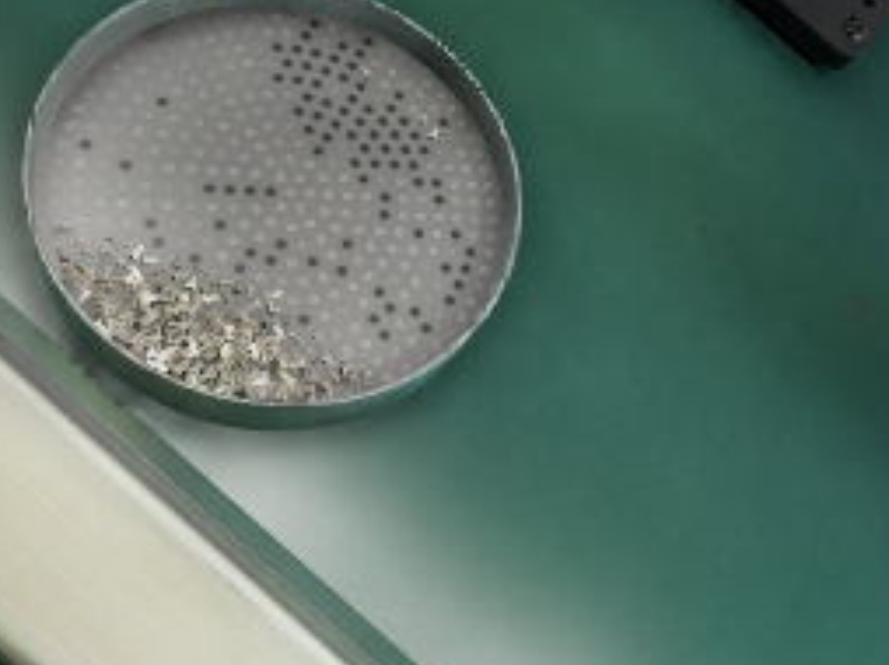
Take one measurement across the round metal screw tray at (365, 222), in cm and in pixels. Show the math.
Real size ≈ 13.2 cm
Edges: (25, 203), (521, 203)
Size in the image = 521 - 25 = 496 px
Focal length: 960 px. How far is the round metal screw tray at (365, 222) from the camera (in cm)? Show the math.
Distance from the camera = focal length * real size / size in the image = 960 * 13.2 / 496 = 25.5 cm
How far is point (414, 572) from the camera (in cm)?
25.0
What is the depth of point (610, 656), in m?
0.26
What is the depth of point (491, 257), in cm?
28.2
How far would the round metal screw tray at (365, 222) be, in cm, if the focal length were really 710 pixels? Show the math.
Distance from the camera = focal length * real size / size in the image = 710 * 13.2 / 496 = 18.9 cm
